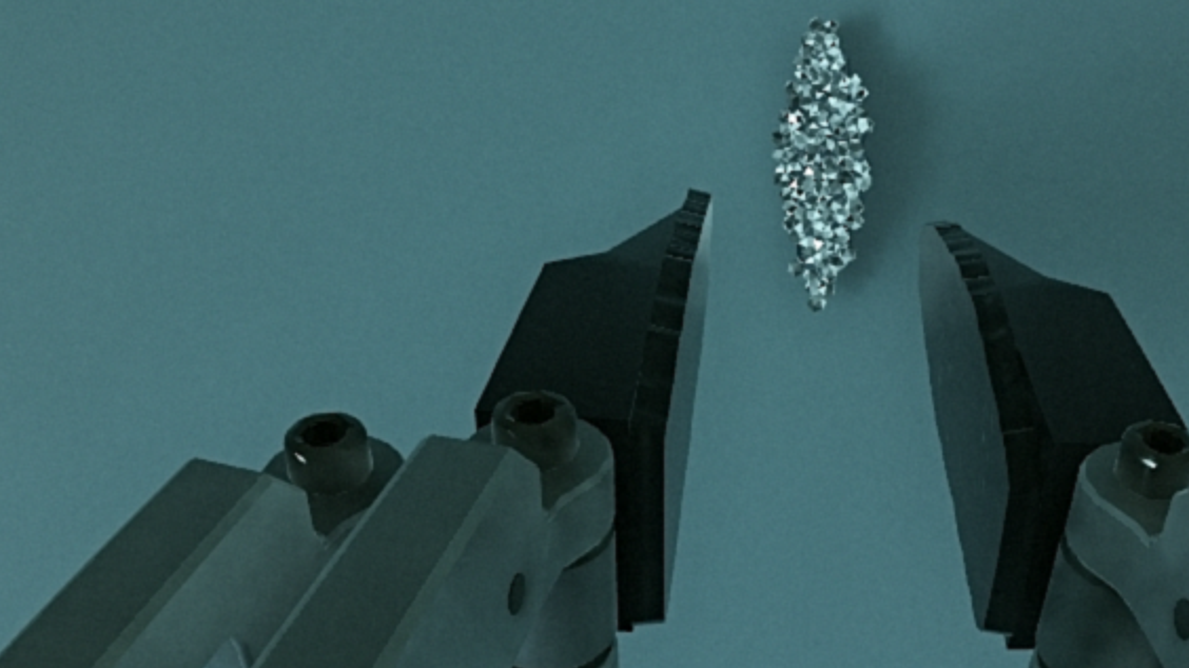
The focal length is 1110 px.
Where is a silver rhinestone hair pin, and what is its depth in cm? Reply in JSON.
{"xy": [819, 197], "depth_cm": 15.6}
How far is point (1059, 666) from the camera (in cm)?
7.3
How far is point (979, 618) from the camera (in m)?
0.083
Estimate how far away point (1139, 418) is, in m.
0.078
